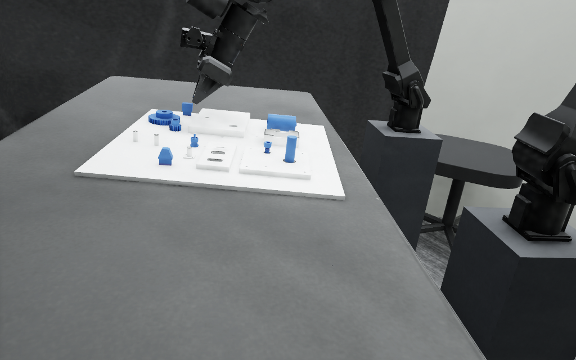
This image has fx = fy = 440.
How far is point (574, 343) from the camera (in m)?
0.603
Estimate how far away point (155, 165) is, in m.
0.661
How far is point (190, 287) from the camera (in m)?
0.409
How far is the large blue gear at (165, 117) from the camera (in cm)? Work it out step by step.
Real span ≈ 6.2 cm
Opposite edges: (148, 117), (179, 117)
Apparent span = 179 − 148 = 31 px
Depth = focal length × real span / apparent span = 440 × 6.2 / 31 = 88.0 cm
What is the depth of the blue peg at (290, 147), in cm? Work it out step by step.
Real span ≈ 4.4 cm
Opposite edges: (289, 162), (292, 135)
Apparent span = √((292 − 289)² + (162 − 135)²) = 27 px
Depth = focal length × real span / apparent span = 440 × 4.4 / 27 = 71.7 cm
